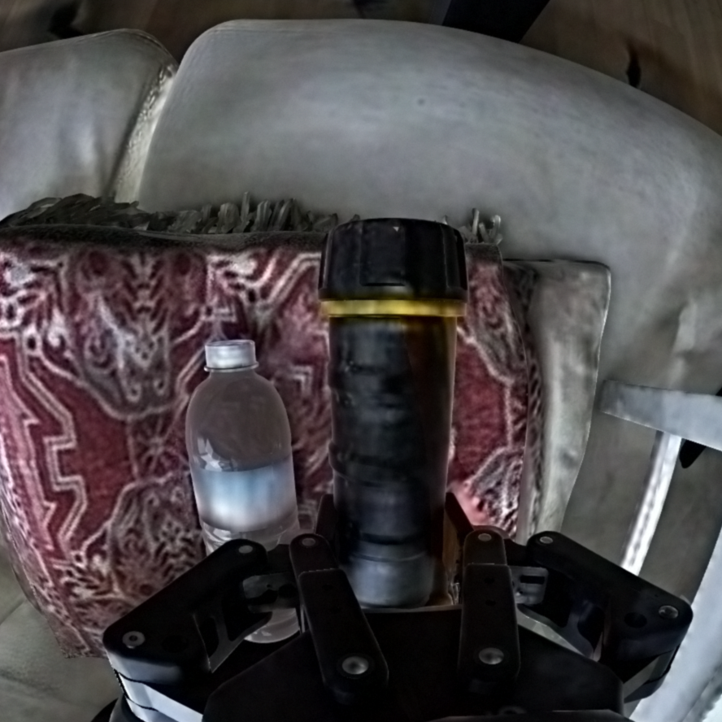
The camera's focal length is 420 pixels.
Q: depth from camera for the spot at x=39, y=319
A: The spot at x=39, y=319 lies at roughly 17cm from the camera.
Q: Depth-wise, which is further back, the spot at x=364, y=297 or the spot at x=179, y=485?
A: Of the spot at x=364, y=297 and the spot at x=179, y=485, the one farther from the camera is the spot at x=179, y=485.
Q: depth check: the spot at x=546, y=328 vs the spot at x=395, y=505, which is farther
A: From the camera's viewpoint, the farther of the spot at x=546, y=328 and the spot at x=395, y=505 is the spot at x=546, y=328.
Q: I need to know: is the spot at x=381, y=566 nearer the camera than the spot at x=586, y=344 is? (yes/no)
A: Yes.
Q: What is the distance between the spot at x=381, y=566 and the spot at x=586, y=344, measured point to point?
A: The Euclidean distance from the spot at x=381, y=566 to the spot at x=586, y=344 measures 24cm.
